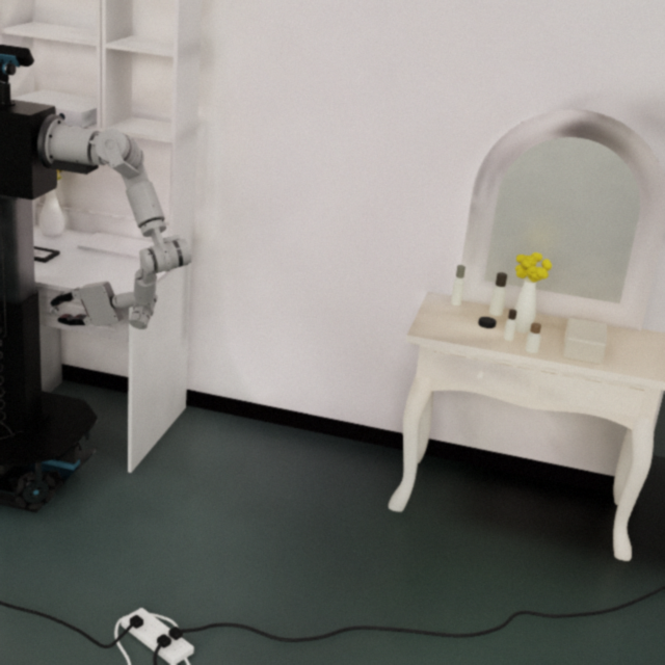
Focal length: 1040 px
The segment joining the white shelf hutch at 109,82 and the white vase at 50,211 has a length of 0.65 m.
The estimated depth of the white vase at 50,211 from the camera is 4.30 m.
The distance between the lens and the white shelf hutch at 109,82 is 3.95 m.
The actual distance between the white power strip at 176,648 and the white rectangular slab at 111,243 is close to 1.79 m.
